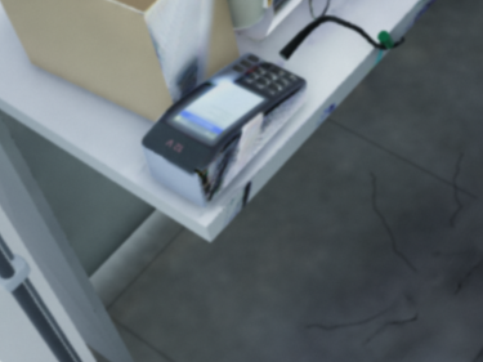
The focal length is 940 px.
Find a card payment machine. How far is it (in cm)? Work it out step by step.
Location: (235, 128)
Opposite edges: (163, 183), (274, 64)
Span in pixels = √((274 − 163)² + (183 − 64)²) = 163 px
Actual span ≈ 16.6 cm
Depth = focal length × actual span / span in pixels = 940 × 16.6 / 163 = 95.7 cm
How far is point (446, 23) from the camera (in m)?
2.115
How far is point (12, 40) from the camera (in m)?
1.051
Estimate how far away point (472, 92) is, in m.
2.010
